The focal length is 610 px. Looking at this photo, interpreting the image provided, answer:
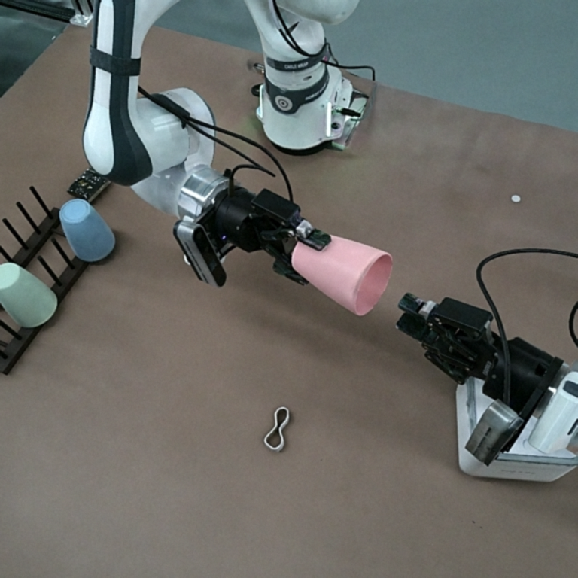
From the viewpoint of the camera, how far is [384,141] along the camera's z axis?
4.106 ft

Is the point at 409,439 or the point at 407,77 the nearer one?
the point at 409,439

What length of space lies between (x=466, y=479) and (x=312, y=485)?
0.228 meters

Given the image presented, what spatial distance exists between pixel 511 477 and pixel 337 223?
0.535 m

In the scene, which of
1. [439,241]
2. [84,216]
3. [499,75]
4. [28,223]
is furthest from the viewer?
[499,75]

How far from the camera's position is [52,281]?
3.717 ft

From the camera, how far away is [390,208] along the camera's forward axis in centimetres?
116.6

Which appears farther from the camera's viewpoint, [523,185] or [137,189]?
[523,185]

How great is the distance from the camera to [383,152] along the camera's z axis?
1238mm

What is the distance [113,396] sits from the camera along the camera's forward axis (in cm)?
101.1

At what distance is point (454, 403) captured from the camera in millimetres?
967

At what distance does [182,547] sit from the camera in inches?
34.89

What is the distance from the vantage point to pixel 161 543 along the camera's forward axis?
2.924ft

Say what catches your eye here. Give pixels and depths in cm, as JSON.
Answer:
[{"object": "black cup rack", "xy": [51, 228], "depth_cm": 117.9}, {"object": "light green cup", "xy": [34, 303], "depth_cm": 103.2}, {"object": "blue cup", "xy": [82, 238], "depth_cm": 107.4}, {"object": "pink cup", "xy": [366, 265], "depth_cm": 69.0}]

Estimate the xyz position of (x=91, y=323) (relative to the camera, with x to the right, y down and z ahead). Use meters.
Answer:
(-0.350, 0.062, 1.082)

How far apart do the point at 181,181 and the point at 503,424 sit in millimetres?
510

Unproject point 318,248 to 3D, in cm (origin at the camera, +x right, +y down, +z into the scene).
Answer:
(3.5, -4.7, 71.6)

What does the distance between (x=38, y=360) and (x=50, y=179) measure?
410 mm
